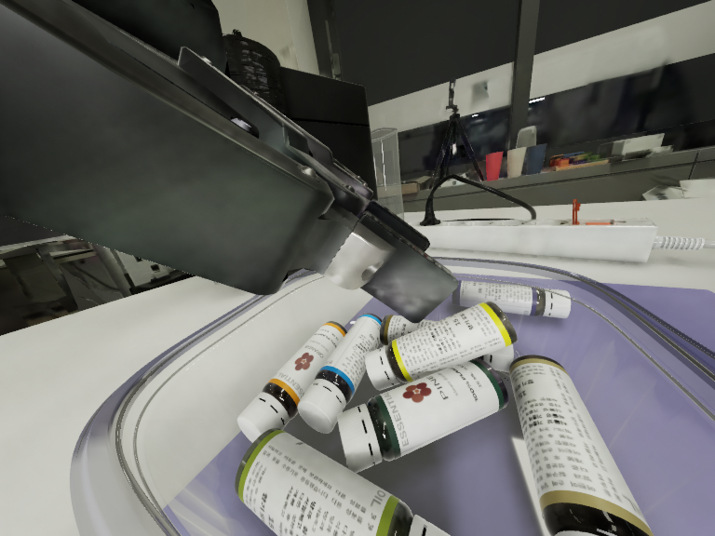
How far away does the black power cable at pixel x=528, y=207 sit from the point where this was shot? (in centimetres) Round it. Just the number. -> 29
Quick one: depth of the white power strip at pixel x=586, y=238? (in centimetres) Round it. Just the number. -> 24
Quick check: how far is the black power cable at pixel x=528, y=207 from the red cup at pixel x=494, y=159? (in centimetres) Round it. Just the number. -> 116
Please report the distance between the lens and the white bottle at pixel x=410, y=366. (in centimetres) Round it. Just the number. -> 11
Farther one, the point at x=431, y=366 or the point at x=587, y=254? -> point at x=587, y=254
